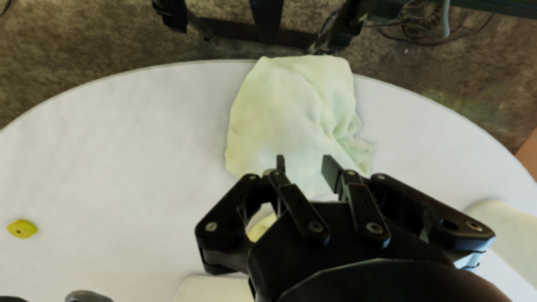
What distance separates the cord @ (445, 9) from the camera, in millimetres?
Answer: 149
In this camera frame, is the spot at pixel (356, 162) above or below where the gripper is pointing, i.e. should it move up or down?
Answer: down
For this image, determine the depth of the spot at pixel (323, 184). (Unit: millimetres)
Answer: 249
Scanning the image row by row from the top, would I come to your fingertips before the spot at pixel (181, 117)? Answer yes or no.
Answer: no
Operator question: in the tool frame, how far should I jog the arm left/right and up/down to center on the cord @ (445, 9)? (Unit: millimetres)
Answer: 124 to the right / 138 up
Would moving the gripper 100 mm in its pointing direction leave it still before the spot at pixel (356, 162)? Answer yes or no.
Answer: no
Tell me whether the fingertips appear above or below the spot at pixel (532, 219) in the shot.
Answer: above
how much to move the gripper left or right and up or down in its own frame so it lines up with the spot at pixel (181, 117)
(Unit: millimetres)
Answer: 151 to the left / 35 up
